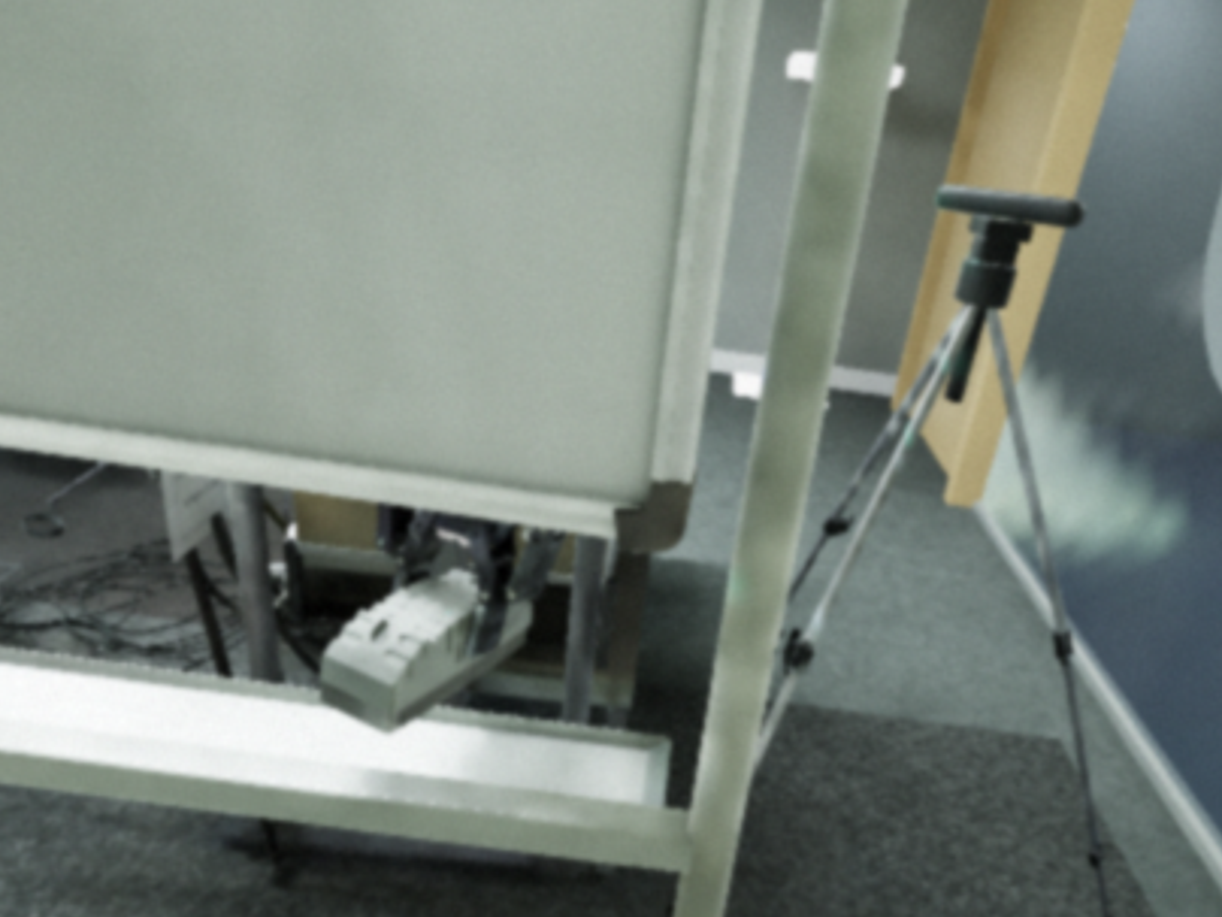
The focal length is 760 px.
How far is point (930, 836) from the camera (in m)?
1.342
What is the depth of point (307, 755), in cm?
50.7
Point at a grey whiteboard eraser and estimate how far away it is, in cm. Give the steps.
Position in the image: (424, 621)
Edges: (389, 596), (453, 692)
Size in pixels = √((453 − 389)² + (692 − 596)²) = 115 px
True size ≈ 7.3 cm
Depth = focal length × true size ÷ size in pixels = 760 × 7.3 ÷ 115 = 48.2 cm
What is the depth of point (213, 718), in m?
0.524
